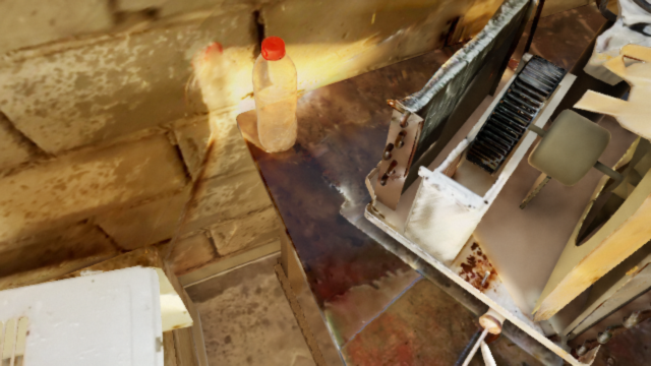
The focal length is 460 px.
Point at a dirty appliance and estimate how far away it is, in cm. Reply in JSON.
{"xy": [569, 235], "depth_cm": 68.1}
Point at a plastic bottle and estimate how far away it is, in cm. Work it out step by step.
Position in the image: (278, 95)
Edge pixels: (255, 102), (296, 102)
Size in the image = 296 − 255 = 41 px
True size ≈ 6.1 cm
Distance = focal length × true size ÷ size in the image = 460 × 6.1 ÷ 41 = 68.4 cm
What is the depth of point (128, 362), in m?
0.546
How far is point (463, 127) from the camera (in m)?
0.782
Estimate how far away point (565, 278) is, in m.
0.521
